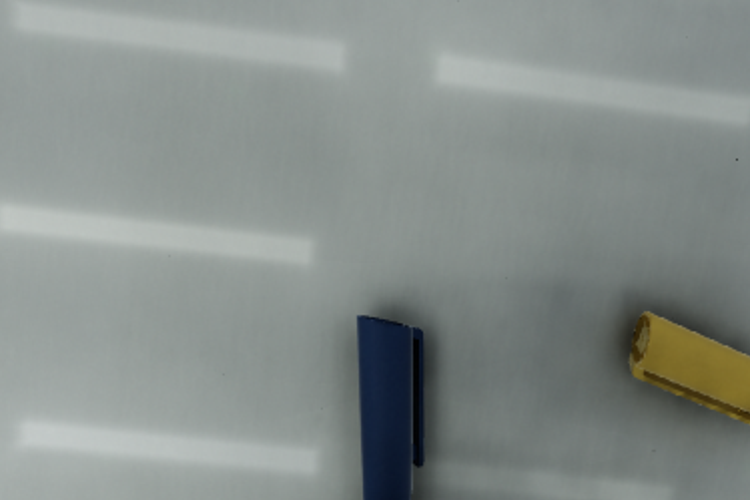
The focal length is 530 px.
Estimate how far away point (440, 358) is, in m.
0.121
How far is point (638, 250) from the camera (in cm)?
11.8
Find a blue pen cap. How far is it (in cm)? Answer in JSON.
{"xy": [388, 416], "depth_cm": 11.0}
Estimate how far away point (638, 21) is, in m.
0.111
